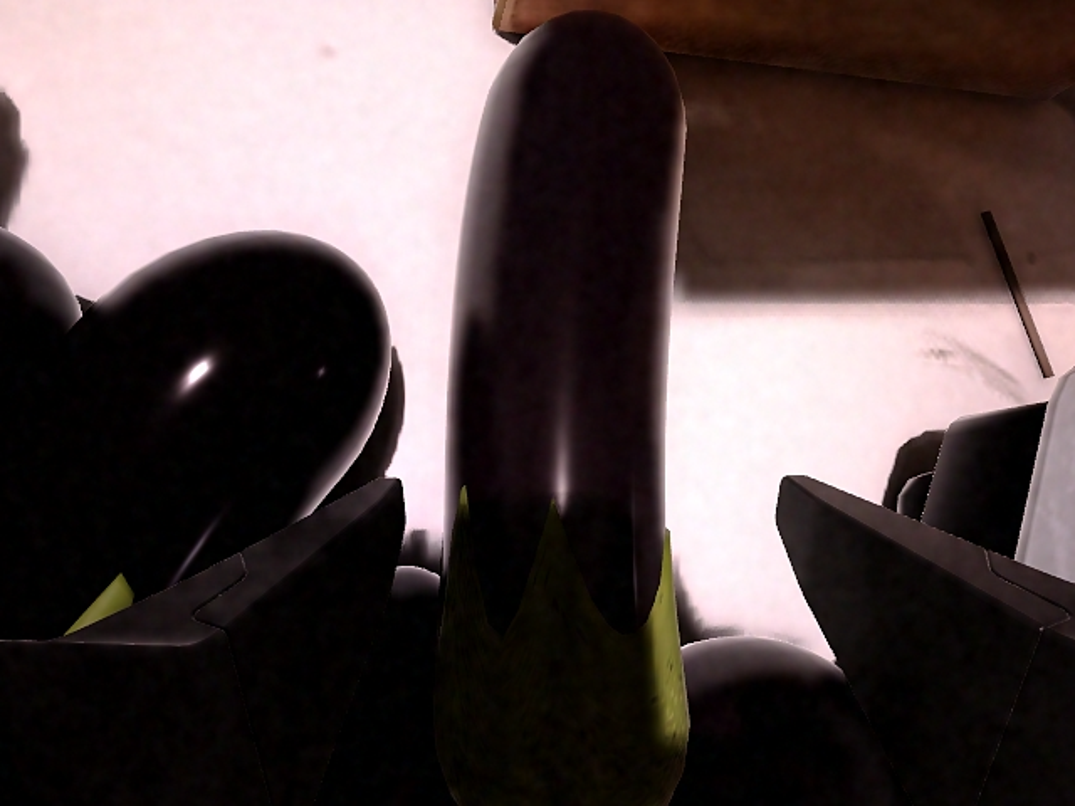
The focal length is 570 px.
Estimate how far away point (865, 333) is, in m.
0.228
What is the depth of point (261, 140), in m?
0.177
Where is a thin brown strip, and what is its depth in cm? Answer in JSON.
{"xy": [1006, 271], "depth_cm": 25.5}
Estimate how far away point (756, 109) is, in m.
0.236
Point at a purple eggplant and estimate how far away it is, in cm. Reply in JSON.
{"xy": [576, 326], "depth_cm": 12.0}
